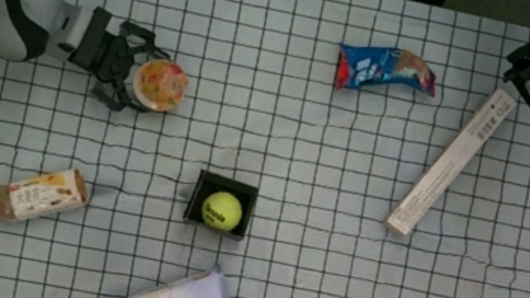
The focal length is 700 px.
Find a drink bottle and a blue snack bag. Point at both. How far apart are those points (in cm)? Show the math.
Drink bottle: at (9, 208), depth ≈ 115.3 cm
Blue snack bag: at (374, 61), depth ≈ 120.5 cm
Offset across the image ≈ 66.9 cm
Depth offset = 120.5 - 115.3 = 5.2 cm
Straight-line distance = √(offset across the image² + depth offset²) = √(66.9² + 5.2²) = 67.1 cm
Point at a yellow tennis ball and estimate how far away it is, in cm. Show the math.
Pixel: (219, 207)
Opposite edges: (204, 204), (240, 216)
Size in the image = √((240 - 204)² + (216 - 204)²) = 38 px
Physical size ≈ 6.5 cm
Distance = focal length × physical size / size in the image = 700 × 6.5 / 38 = 119.7 cm
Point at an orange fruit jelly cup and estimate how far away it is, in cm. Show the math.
Pixel: (162, 84)
Opposite edges: (133, 84), (188, 84)
Size in the image = 188 - 133 = 55 px
Physical size ≈ 9.4 cm
Distance = focal length × physical size / size in the image = 700 × 9.4 / 55 = 119.6 cm
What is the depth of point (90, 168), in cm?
122.3
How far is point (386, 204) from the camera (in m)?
1.247
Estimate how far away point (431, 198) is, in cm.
121.0
